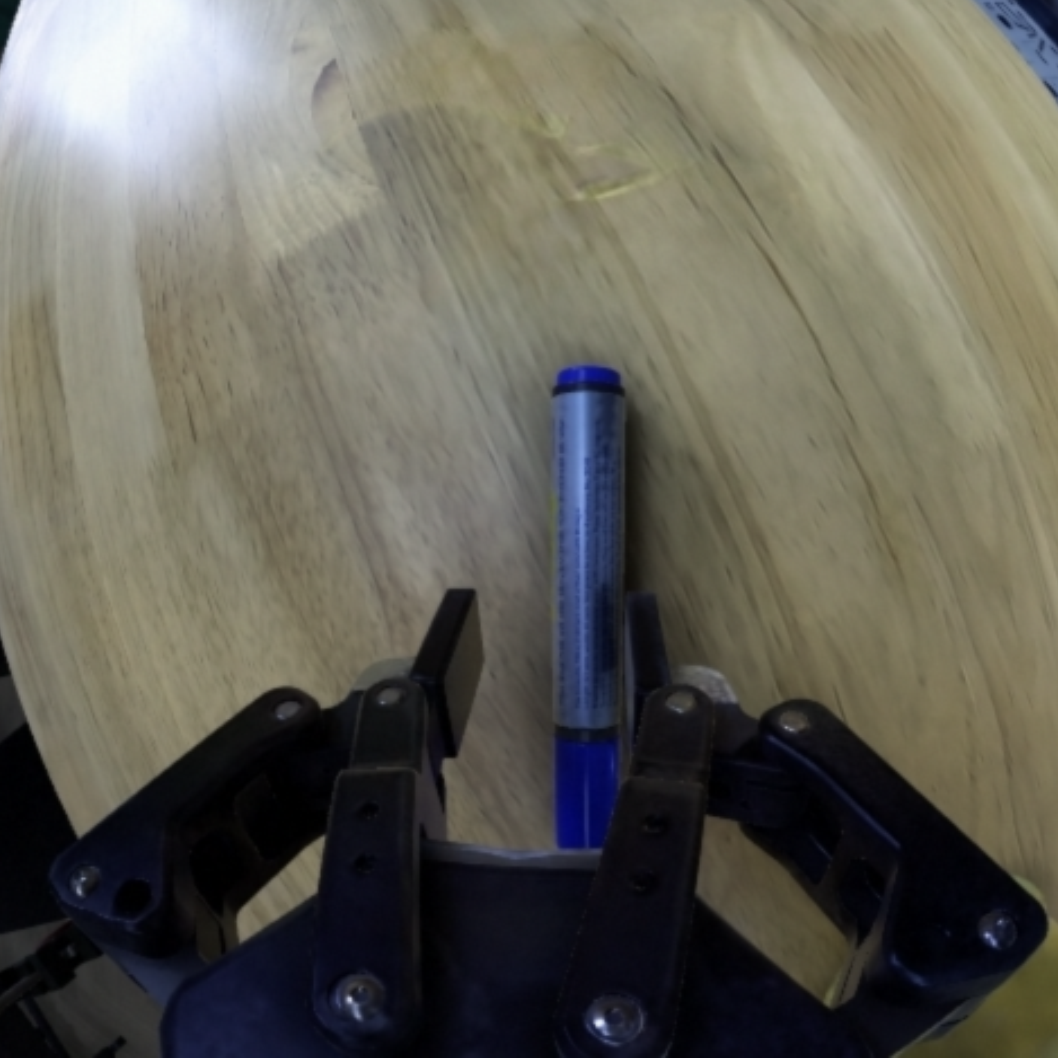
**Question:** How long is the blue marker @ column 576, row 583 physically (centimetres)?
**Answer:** 9.2

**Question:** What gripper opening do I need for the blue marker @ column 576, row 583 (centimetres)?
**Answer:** 1.7

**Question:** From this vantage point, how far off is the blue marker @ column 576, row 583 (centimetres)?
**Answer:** 14.2

